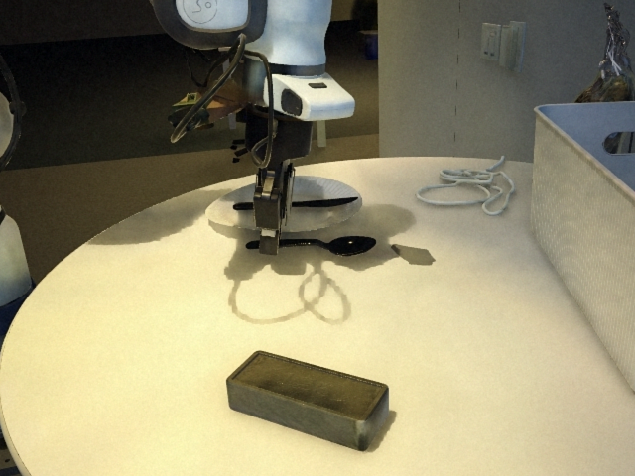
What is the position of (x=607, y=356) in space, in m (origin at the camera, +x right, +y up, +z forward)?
(0.260, -0.106, 0.577)

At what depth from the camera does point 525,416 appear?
509 millimetres

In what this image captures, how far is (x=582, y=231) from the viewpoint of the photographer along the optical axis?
629 millimetres

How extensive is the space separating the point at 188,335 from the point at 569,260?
1.320 feet

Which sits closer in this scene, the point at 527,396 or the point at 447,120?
the point at 527,396

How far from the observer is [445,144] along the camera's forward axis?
100.12 inches

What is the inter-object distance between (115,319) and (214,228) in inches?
9.81

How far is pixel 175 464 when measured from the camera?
18.80 inches

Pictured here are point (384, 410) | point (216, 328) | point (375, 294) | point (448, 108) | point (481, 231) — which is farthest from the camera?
point (448, 108)

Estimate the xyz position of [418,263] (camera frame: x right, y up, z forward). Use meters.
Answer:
(0.120, -0.030, 0.766)

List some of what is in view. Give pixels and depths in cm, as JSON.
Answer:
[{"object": "white cable", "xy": [464, 178], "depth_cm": 101.9}, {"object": "clear bag", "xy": [618, 74], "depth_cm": 76.8}, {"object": "knife", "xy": [350, 199], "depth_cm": 92.7}, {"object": "black spoon", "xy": [361, 245], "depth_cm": 77.6}, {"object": "dark grey block", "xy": [257, 385], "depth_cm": 51.7}]

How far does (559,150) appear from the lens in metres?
0.69

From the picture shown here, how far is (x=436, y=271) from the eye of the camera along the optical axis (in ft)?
2.44

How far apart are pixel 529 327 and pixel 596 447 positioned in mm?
166

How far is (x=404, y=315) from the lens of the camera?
2.157ft

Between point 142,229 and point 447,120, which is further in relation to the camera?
point 447,120

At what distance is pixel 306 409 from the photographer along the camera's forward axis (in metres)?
0.49

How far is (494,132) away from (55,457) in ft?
6.08
